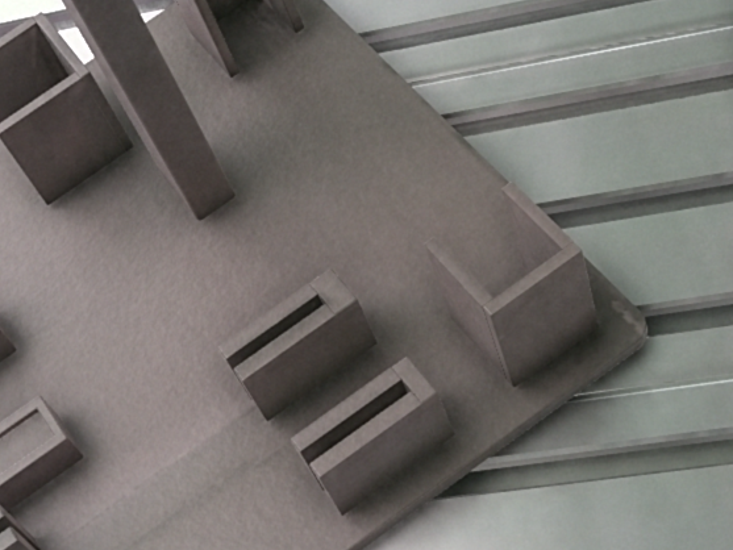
**Give the depth of the parts holder seen at column 229, row 270 relative to the camera. Give it in inches.**
about 18 inches

**How far away from the viewer does the point at column 706, row 512 sit in inches?**
about 15 inches

**Estimate the real-world distance between the point at column 507, row 446 and the parts holder seen at column 229, row 270. Give it in inches.**
about 4 inches

**Estimate depth: the point at column 516, row 240. Give it in inches.**
about 17 inches

**The point at column 407, row 238 or the point at column 723, row 536: which one is nearer the camera?**
the point at column 723, row 536

**Estimate the camera's range to the point at column 245, row 508. Give it in inches.**
about 16 inches

**Say how far the point at column 245, row 508 is from the point at column 723, row 536. Give it in inches.**
about 5 inches

**What's the spatial distance between the point at column 706, row 512 and the point at column 407, row 238 in inches?**
about 5 inches

